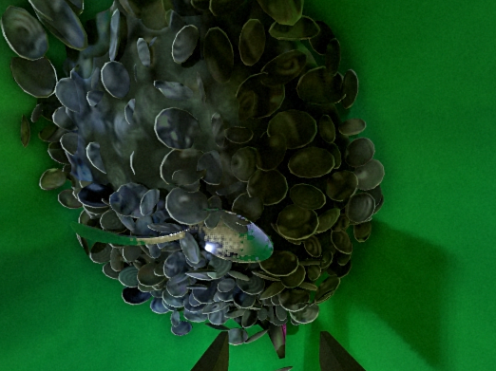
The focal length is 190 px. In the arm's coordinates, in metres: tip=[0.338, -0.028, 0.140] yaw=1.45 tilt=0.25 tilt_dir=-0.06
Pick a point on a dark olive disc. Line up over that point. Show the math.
Dark olive disc: at (285, 261)
Where the gripper would land: (269, 252)
Gap right in the picture ≈ 0.011 m
Gap up in the picture ≈ -0.009 m
Picture right, in the arm's axes = (cos(yaw), sin(yaw)) = (cos(1.45), sin(1.45)) = (0.121, 0.993)
Picture up, in the arm's axes = (-sin(yaw), cos(yaw)) = (-0.993, 0.121)
Move = gap right · picture right + gap up · picture up = 0.011 · (0.121, 0.993) + (-0.009) · (-0.993, 0.121) = (0.010, 0.010) m
Goal = tip + move = (0.338, -0.028) + (0.010, 0.010) = (0.348, -0.018) m
Distance to move = √(0.010² + 0.010²) = 0.014 m
Lined up already (within 0.02 m)? 0.014 < 0.02, so yes
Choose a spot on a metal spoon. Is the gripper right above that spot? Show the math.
Metal spoon: at (228, 241)
Where the gripper would land: (269, 252)
Gap right in the picture ≈ -0.027 m
Gap up in the picture ≈ 0.008 m
Picture right, in the arm's axes = (cos(yaw), sin(yaw)) = (cos(1.45), sin(1.45)) = (0.121, 0.993)
Picture up, in the arm's axes = (-sin(yaw), cos(yaw)) = (-0.993, 0.121)
Move = gap right · picture right + gap up · picture up = -0.027 · (0.121, 0.993) + 0.008 · (-0.993, 0.121) = (-0.011, -0.026) m
Goal = tip + move = (0.338, -0.028) + (-0.011, -0.026) = (0.327, -0.054) m
Distance to move = √((-0.011)² + (-0.026)²) = 0.028 m
Lined up (within 0.02 m)? 0.028 ≥ 0.02, so no
